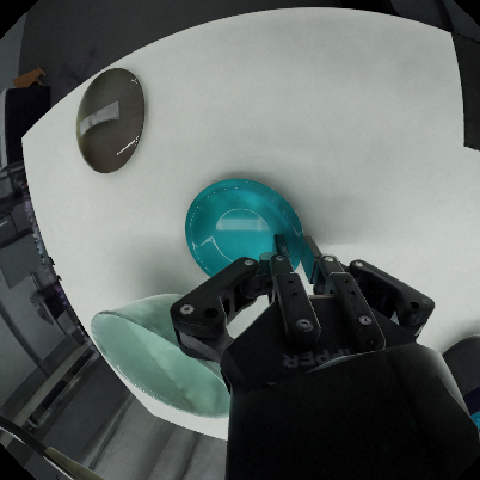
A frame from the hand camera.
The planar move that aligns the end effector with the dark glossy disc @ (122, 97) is 150 millimetres left and 132 millimetres up.
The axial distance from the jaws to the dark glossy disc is 31 millimetres.
